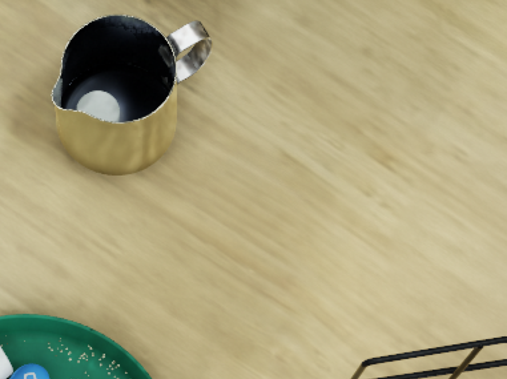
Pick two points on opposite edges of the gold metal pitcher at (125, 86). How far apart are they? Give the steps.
True size ≈ 7.7 cm
Edge pixels: (61, 58), (176, 109)
Size in the image = √((176 - 61)² + (109 - 58)²) = 126 px
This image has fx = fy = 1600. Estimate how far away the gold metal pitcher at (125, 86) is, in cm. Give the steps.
Depth = focal length × true size / size in the image = 1600 × 7.7 / 126 = 97.8 cm
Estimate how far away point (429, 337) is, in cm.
100.5
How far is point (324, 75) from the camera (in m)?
1.041
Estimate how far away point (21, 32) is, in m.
1.037
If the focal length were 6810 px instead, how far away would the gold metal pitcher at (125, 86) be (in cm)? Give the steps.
Depth = focal length × true size / size in the image = 6810 × 7.7 / 126 = 416.2 cm
